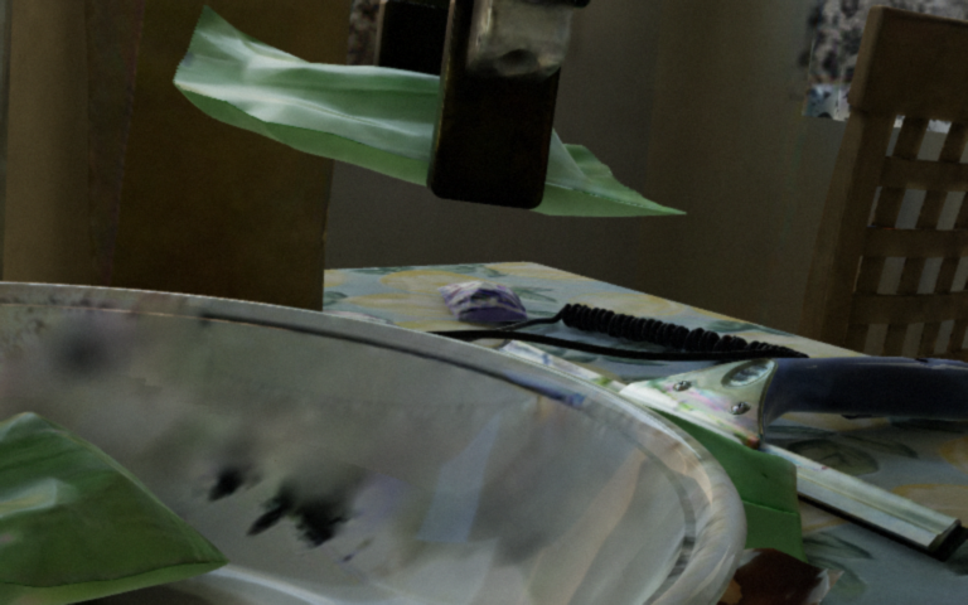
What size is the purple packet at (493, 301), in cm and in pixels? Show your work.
Actual span ≈ 4.4 cm
Edge pixels: (445, 301), (520, 301)
Span in pixels = 520 - 445 = 75 px
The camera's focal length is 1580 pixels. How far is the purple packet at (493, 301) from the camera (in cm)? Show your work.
Depth = focal length * actual span / span in pixels = 1580 * 4.4 / 75 = 92.7 cm
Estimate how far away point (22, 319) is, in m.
0.496
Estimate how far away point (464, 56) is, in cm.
29.1
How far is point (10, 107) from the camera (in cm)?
72.1
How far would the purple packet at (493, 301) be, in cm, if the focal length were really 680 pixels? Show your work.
Depth = focal length * actual span / span in pixels = 680 * 4.4 / 75 = 39.9 cm
